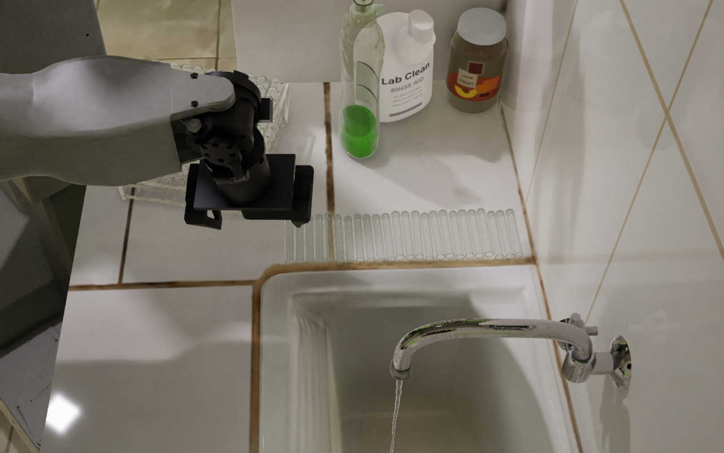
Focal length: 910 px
Tell me how far into the scene the clear glass tube located at 288,225 sits, measured from the camera.

110.1 centimetres.

Tell me how far into the scene the cylindrical container located at 464,70 sits, measured from the camera.

119.6 centimetres.

Give me the range from the camera to the chrome tap located at 613,363.

79.2 centimetres.

What's the 3D distance the chrome tap located at 613,363 to the clear glass tube located at 288,225?

45.3 centimetres.

Estimate how far from the lens the spot at 437,56 is.

126.7 centimetres.

